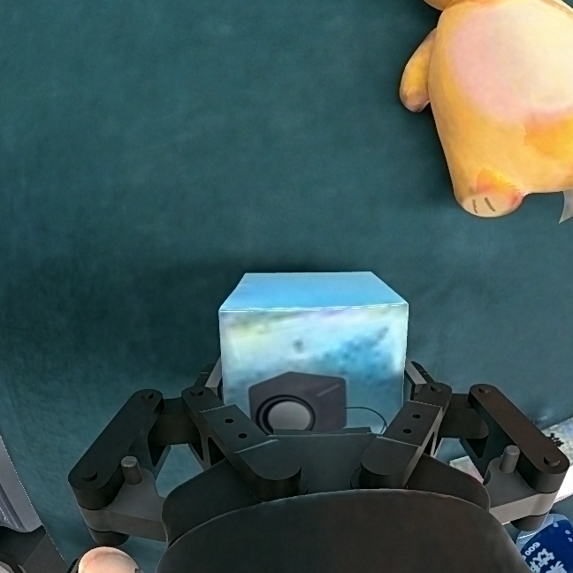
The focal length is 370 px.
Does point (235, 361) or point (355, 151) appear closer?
point (235, 361)

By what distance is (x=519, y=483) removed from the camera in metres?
0.080

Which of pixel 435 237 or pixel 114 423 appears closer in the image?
pixel 114 423

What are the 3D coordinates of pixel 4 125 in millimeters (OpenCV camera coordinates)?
(-238, -125, 220)

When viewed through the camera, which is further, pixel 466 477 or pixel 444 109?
pixel 444 109

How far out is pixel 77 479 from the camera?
0.077 metres

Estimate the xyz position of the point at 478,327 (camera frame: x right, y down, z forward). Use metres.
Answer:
(0.142, 0.034, 0.246)

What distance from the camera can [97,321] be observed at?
251 mm

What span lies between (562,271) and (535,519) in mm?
234

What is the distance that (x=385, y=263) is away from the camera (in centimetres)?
23.7

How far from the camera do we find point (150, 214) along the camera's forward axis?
0.233m

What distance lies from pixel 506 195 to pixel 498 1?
0.104 meters

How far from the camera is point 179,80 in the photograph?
21.3 cm

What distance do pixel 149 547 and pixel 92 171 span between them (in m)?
0.373

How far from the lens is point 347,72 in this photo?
0.690 ft

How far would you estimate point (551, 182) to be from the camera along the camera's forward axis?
0.488ft

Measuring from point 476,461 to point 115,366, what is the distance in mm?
248
